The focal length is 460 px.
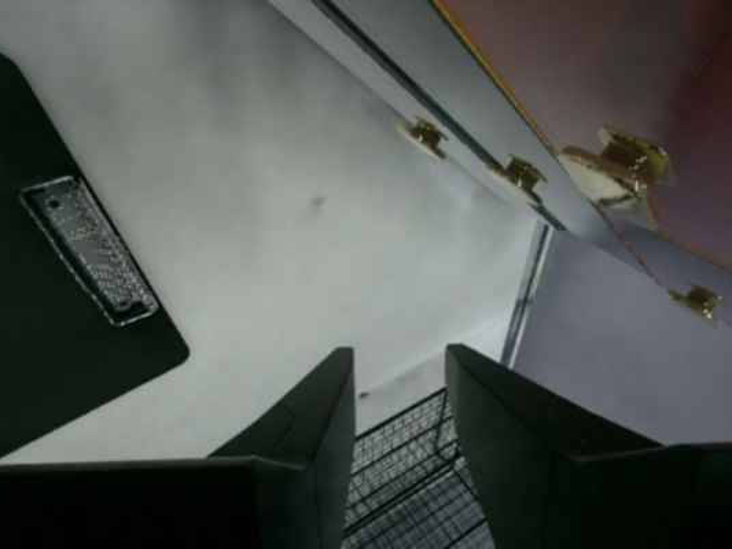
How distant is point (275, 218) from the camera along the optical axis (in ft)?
1.022

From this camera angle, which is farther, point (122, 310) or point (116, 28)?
point (122, 310)

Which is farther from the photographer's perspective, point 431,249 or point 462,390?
point 431,249

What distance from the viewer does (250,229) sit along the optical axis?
0.306 meters

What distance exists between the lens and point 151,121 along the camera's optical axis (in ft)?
0.777

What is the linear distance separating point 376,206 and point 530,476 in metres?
0.300

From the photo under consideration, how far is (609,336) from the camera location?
58.7 centimetres

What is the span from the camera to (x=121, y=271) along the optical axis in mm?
269

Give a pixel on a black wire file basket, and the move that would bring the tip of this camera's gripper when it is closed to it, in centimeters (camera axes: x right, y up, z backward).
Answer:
(442, 390), offset (7.5, -10.3, -38.3)

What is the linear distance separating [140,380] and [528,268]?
0.443 meters

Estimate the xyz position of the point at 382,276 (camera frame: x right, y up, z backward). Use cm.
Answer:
(1.5, -0.2, -40.6)

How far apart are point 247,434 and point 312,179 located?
0.259 metres

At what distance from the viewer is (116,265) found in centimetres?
26.6

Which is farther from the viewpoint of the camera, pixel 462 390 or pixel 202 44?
pixel 202 44

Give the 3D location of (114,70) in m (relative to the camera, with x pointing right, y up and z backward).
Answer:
(-0.119, 0.097, -0.216)

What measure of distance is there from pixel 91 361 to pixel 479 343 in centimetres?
43.4

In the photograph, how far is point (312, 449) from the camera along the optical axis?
6.3 centimetres

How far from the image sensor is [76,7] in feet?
0.644
